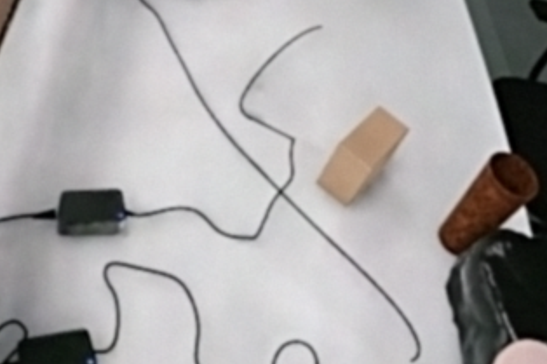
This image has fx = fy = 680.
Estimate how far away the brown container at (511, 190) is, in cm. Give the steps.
True size ≈ 7.2 cm
Edges: (467, 188), (503, 223)
Apparent size = √((503 − 467)² + (223 − 188)²) = 50 px
Depth = focal length × true size ÷ apparent size = 680 × 7.2 ÷ 50 = 97.9 cm
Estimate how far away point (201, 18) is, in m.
1.158
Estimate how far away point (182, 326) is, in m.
0.821
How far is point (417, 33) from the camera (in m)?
1.328
